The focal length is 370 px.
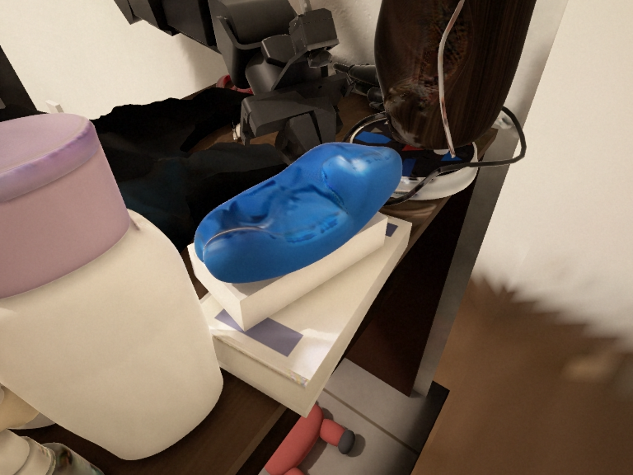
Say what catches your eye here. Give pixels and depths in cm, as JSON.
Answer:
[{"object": "blue cloth pouch", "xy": [339, 185], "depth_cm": 25.3}]

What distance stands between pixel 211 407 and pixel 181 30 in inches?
16.84

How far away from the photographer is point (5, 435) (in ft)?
0.507

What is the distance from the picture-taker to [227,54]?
0.348 metres

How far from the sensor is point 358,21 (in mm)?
551

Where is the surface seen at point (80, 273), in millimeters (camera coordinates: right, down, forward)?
(-82, 12, 129)

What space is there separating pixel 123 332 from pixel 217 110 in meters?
0.430

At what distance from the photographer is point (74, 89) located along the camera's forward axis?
1275 millimetres

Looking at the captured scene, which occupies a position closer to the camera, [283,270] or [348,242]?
[283,270]

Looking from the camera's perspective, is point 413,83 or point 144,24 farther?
point 144,24

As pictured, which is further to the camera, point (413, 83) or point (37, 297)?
point (413, 83)

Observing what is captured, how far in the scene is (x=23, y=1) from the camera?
113.4 centimetres

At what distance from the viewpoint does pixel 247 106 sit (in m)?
0.306

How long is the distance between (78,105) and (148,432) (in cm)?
148.6

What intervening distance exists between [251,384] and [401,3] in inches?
11.86

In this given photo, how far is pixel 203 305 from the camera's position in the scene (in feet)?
0.805

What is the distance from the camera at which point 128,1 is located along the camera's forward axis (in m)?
0.495

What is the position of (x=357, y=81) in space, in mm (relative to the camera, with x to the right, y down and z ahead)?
(64, -246, 585)
